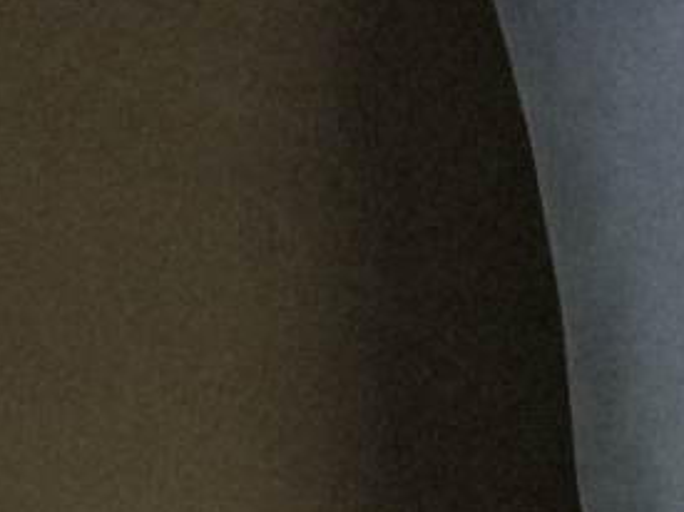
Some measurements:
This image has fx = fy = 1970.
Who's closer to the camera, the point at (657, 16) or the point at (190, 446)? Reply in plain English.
Closer: the point at (657, 16)
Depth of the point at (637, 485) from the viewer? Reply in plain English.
Approximately 27.9 cm.
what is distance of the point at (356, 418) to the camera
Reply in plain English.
Close to 35.8 cm.
